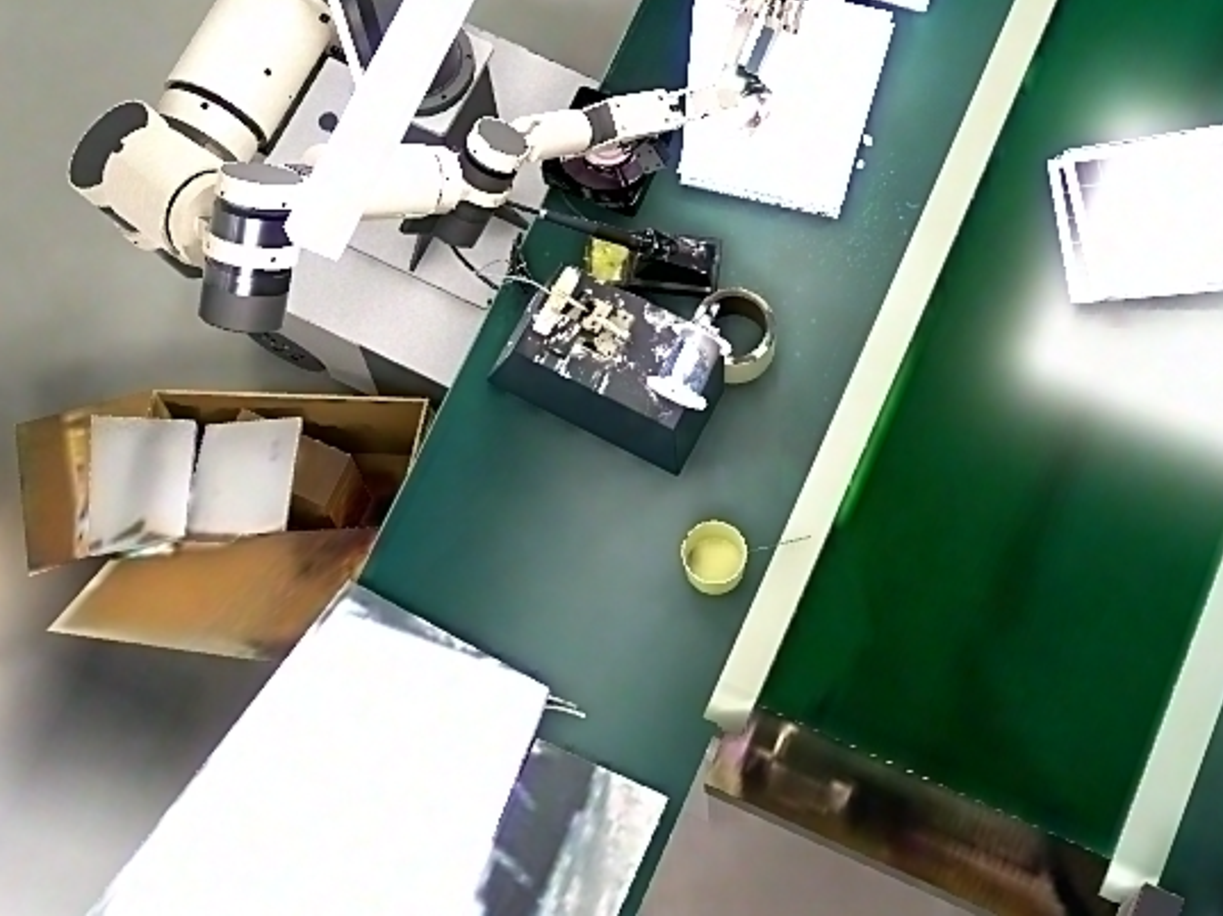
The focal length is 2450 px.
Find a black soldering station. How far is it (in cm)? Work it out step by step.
Pixel: (529, 367)
Opposite edges: (528, 305), (719, 400)
Size in pixels = sqrt((719 - 528)^2 + (400 - 305)^2) = 213 px
Physical size: about 24.0 cm
Distance = focal length * physical size / size in pixels = 2450 * 24.0 / 213 = 276.1 cm
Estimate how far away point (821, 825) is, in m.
2.584
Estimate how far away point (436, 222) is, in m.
2.319
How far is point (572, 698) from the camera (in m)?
2.647
